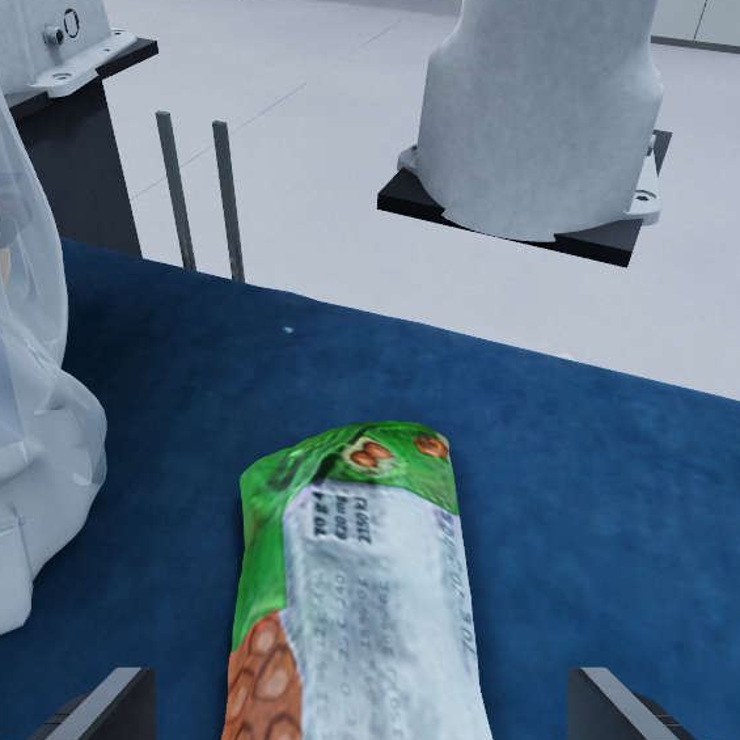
How far in front of the tool tip does point x=322, y=439 sit along the gripper's pointing direction, ignoring sideways offset (metres)? Return JSON.
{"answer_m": 0.139}

Does the direction the gripper faces take it within 0.01 m of point x=287, y=537? Return JSON.
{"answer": false}

You're trying to reach point x=322, y=439. Move left or right? Return JSON.
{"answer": "left"}

Project the fingertip-to-point x=287, y=537 vector onto the approach axis: how long is it (metres)? Return JSON.
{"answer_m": 0.090}

